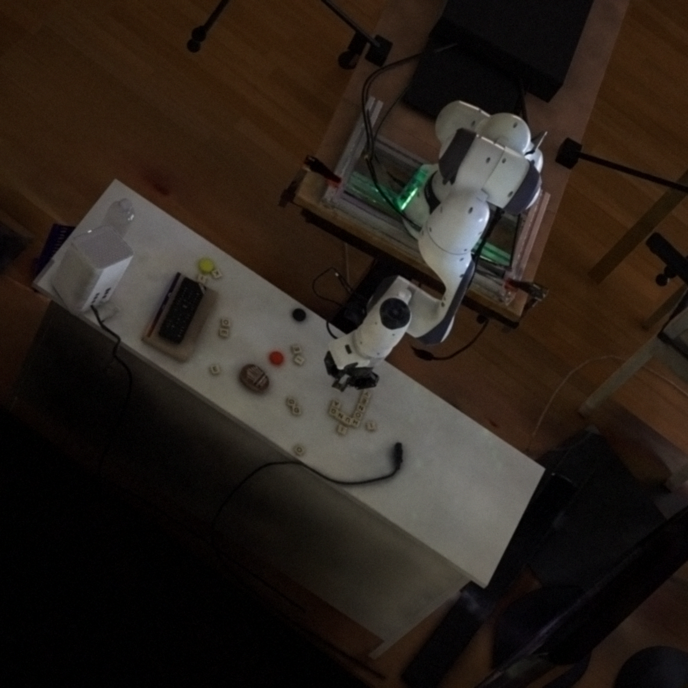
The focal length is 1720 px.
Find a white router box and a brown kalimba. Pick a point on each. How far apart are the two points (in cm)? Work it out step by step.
White router box: pixel (90, 250), depth ≈ 363.7 cm
Brown kalimba: pixel (251, 381), depth ≈ 384.9 cm
Offset across the image ≈ 43.5 cm
Depth offset = 384.9 - 363.7 = 21.2 cm
Straight-line distance = sqrt(offset across the image^2 + depth offset^2) = sqrt(43.5^2 + 21.2^2) = 48.4 cm
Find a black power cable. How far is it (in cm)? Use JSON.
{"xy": [399, 446], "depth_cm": 390.5}
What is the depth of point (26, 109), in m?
4.747
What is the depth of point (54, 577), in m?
4.151
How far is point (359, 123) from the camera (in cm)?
414.3
